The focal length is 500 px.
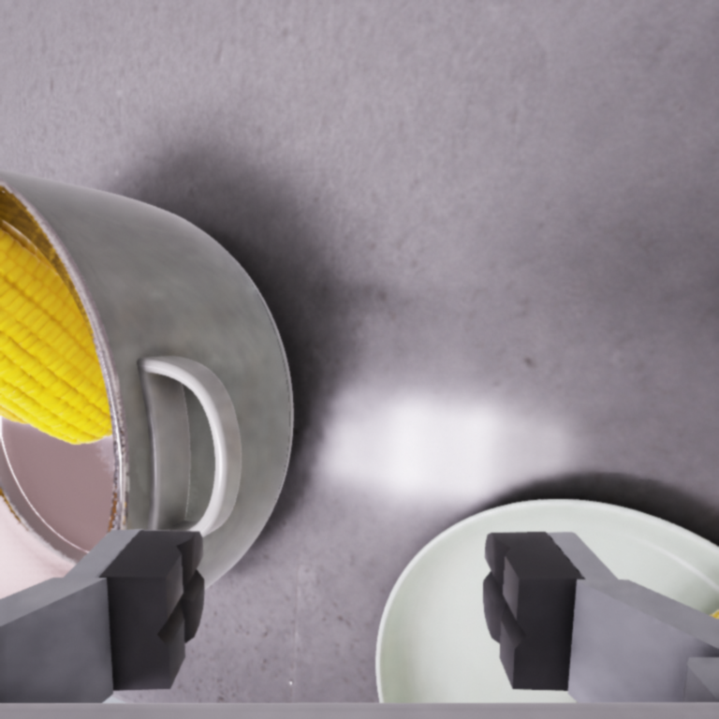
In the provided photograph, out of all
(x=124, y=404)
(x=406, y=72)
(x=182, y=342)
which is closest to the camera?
(x=124, y=404)

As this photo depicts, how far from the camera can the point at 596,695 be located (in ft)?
0.227

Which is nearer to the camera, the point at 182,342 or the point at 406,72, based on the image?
the point at 182,342

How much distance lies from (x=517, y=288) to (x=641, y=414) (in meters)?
0.083

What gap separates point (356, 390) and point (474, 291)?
86mm

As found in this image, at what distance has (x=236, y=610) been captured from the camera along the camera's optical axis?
1.076 feet

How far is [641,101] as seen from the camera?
0.227 metres

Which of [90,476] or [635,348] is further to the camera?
[90,476]

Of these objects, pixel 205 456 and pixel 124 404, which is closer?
pixel 124 404

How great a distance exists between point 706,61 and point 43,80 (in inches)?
16.50

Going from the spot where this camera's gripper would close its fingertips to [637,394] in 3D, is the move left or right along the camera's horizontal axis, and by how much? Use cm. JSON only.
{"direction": "right", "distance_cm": 13.3}

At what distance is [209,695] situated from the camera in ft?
1.117

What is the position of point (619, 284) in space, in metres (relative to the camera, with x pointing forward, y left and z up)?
(0.235, -0.122, 0.036)

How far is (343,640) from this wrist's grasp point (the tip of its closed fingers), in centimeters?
24.7

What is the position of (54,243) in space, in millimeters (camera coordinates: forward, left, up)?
(178, 109, 41)

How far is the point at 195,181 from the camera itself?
32.1 cm

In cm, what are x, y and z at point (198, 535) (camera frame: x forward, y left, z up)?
(8.5, 2.8, -3.0)

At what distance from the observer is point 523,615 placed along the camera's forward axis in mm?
72

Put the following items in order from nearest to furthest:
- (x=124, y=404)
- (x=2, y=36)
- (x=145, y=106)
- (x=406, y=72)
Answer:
(x=124, y=404) < (x=406, y=72) < (x=145, y=106) < (x=2, y=36)

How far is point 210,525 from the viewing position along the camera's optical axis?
17.4 centimetres

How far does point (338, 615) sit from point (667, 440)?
0.676 feet

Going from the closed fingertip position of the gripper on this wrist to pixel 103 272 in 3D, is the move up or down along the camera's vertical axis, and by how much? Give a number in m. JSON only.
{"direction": "up", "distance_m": 0.070}

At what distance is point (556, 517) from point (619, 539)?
0.029 meters

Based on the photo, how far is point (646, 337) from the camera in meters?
0.232

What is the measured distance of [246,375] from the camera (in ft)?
0.775

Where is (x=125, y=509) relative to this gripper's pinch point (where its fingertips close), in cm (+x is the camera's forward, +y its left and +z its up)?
(8.3, 7.9, -1.5)

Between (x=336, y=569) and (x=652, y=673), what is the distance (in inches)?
10.12
